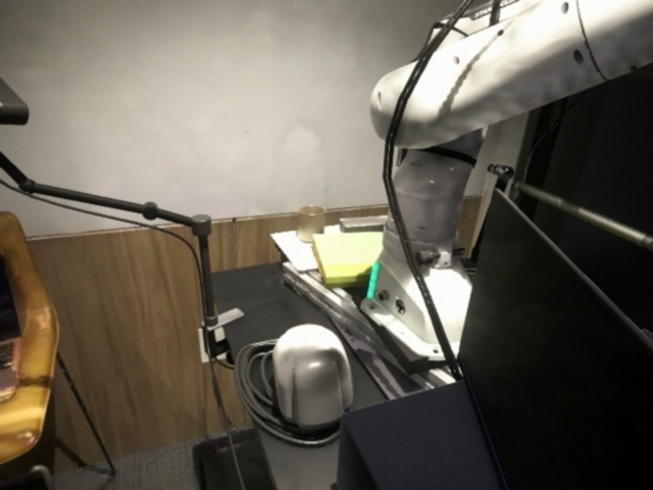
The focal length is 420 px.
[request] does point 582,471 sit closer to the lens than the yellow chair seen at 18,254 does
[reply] yes
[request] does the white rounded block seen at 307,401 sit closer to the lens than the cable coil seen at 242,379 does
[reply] yes
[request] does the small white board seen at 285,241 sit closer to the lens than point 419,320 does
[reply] no
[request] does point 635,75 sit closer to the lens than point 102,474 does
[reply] yes
